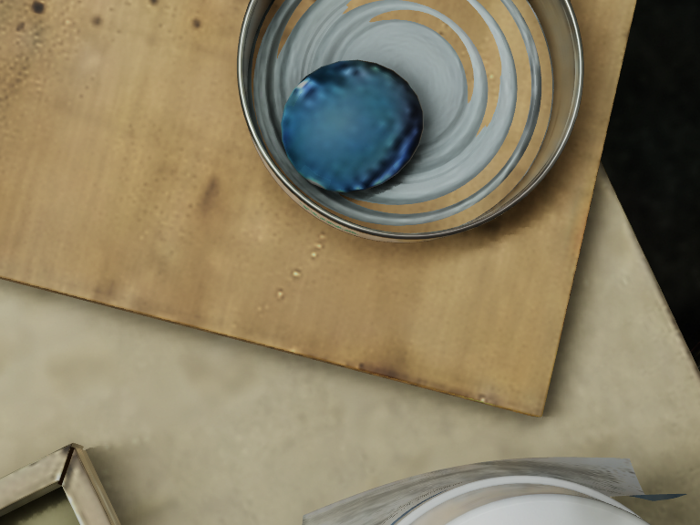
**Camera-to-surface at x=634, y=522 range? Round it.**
44 cm.

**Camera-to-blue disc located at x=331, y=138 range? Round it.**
66 cm.

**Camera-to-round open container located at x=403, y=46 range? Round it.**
68 cm.

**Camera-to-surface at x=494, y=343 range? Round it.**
68 cm.

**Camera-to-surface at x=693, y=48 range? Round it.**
162 cm.

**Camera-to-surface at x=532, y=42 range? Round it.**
68 cm.

